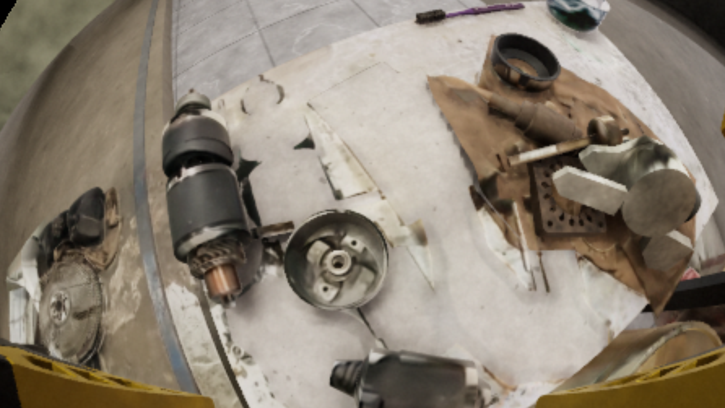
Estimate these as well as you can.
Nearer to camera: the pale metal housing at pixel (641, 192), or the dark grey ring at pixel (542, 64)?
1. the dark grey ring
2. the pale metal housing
2
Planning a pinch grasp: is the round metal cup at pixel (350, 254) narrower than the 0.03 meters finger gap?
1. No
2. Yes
1
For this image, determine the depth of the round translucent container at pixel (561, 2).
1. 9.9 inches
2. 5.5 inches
1
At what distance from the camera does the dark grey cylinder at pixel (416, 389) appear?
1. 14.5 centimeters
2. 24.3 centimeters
1
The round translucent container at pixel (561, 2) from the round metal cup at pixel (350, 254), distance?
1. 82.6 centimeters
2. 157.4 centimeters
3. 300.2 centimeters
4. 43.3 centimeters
4
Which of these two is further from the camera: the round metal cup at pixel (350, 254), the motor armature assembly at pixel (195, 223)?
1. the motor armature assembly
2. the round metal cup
2
